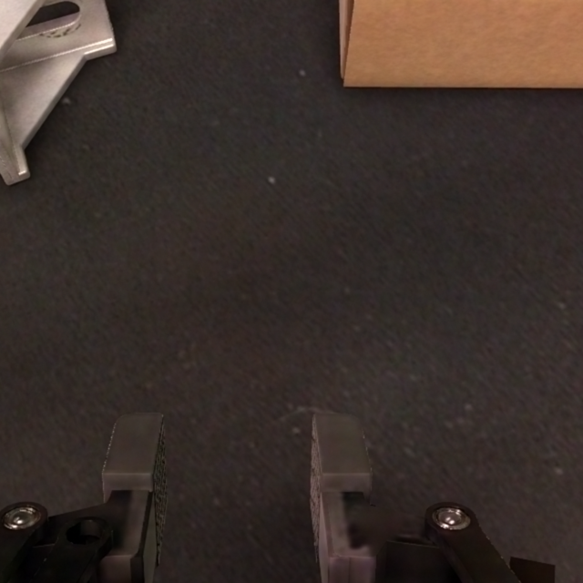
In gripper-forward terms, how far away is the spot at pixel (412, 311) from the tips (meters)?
0.075
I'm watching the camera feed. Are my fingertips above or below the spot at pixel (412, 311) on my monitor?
Below.
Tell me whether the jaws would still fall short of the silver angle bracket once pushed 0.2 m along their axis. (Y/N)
N.
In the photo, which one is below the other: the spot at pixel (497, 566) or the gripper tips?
The spot at pixel (497, 566).
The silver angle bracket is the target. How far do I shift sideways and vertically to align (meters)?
left: 0.063, up: 0.040
